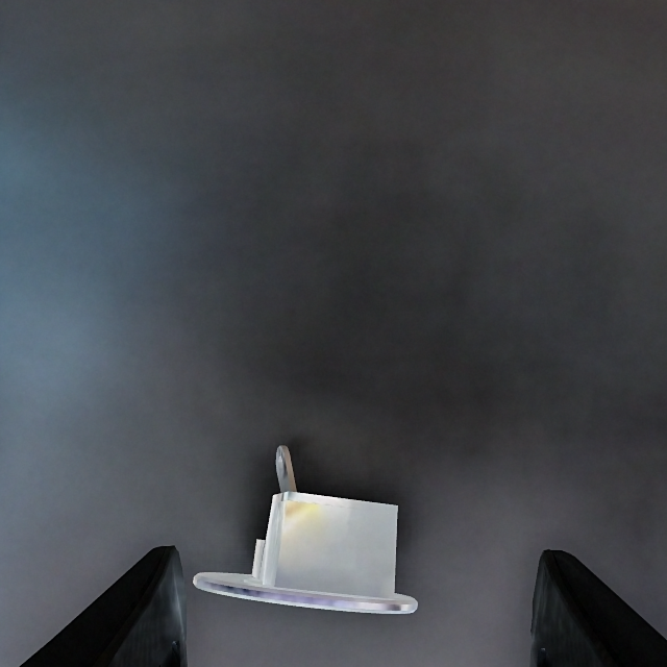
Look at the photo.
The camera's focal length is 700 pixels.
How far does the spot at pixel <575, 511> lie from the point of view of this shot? About 118 millimeters
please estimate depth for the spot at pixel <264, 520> About 118 millimeters
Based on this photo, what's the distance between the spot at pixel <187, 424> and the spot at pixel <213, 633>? About 40 millimeters
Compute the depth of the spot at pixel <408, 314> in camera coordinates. About 108 millimeters
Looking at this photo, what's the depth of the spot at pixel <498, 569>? About 121 millimeters
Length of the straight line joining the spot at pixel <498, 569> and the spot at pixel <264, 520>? About 42 millimeters
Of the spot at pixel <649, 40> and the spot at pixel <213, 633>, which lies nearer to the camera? The spot at pixel <649, 40>
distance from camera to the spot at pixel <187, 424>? About 113 millimeters
